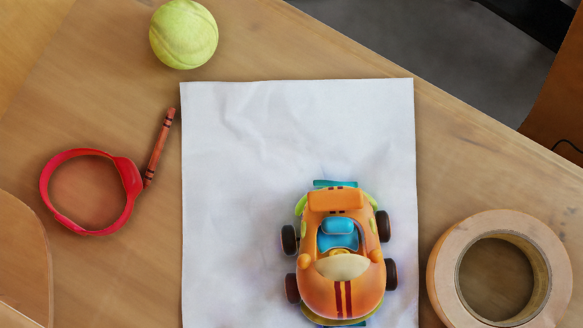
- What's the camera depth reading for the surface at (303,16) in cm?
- Somewhere near 83.6 centimeters.
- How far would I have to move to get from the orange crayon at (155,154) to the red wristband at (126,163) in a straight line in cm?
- My estimate is 3.1 centimeters.
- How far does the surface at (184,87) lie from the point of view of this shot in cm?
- 80.6 centimeters from the camera.
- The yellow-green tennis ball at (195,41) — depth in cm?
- About 77.3 centimeters.
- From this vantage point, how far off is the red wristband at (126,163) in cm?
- Roughly 78.7 centimeters.
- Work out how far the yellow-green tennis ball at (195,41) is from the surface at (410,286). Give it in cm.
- Looks like 28.7 centimeters.
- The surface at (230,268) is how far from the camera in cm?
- Estimated at 79.7 centimeters.
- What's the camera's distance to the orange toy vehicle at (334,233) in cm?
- Depth: 75.2 centimeters.
